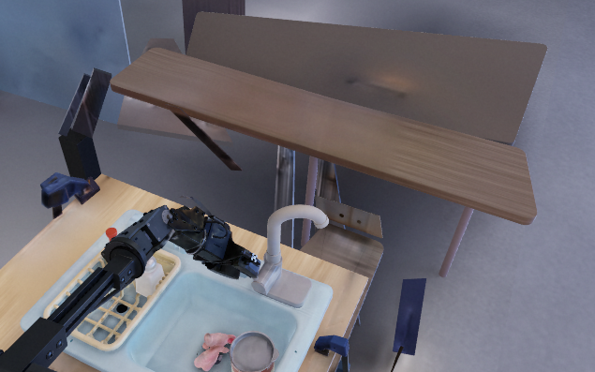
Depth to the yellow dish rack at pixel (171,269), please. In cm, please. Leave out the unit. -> 88.1
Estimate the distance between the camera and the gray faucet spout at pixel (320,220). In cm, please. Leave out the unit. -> 77.9
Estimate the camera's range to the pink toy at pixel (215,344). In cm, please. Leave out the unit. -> 83.0
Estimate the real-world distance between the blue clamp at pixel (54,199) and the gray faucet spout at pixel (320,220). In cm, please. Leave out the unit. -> 53.7
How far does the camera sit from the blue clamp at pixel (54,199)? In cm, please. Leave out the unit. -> 101.4
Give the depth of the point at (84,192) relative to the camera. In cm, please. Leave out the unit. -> 106.8
